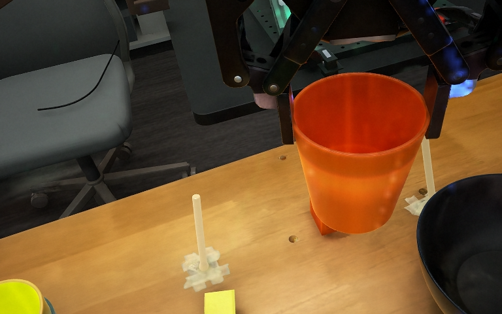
In this image, the depth of the orange cup at (365,136) is roughly 11.2in.
The orange cup at (365,136) measures 2.7in across.
The distance from the camera to the stick at (202,251) is 16.1in.
Along its longest axis, the orange cup at (365,136) measures 3.9in.
